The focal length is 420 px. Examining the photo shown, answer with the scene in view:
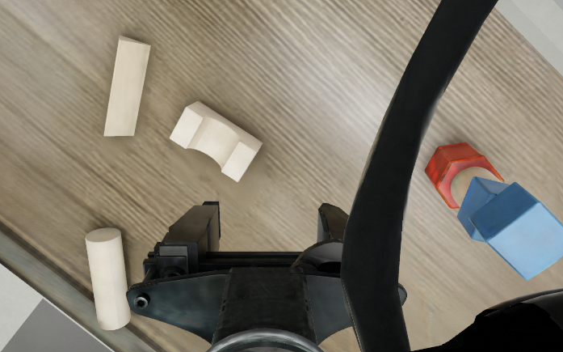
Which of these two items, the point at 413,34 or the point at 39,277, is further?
the point at 39,277

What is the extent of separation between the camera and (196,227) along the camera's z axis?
177 millimetres

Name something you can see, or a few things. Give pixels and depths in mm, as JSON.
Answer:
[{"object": "wooden block", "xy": [233, 140], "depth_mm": 315}, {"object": "blue cube", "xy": [513, 212], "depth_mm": 201}, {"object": "red hexagonal block", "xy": [439, 176], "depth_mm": 288}, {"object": "wooden cylinder", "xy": [115, 277], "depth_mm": 363}]

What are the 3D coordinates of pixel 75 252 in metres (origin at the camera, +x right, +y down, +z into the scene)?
(-0.195, 0.072, 0.389)

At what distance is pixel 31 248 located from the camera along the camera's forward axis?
395 mm

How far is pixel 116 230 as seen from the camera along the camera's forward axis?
36.9 cm

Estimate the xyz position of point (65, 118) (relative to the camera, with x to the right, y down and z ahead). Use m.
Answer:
(-0.182, -0.048, 0.347)

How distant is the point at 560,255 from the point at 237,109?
22.8 centimetres

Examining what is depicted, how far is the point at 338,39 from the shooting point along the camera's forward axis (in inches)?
11.90

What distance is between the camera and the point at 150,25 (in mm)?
315

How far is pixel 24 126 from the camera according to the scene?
1.161 ft

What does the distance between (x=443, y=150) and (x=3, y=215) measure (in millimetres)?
392

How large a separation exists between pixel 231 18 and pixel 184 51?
44 millimetres

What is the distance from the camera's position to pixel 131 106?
0.329 metres

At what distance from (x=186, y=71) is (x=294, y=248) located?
6.70 inches

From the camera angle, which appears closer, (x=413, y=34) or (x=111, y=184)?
(x=413, y=34)

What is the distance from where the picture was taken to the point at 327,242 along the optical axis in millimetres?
157

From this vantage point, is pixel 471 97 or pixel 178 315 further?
pixel 471 97
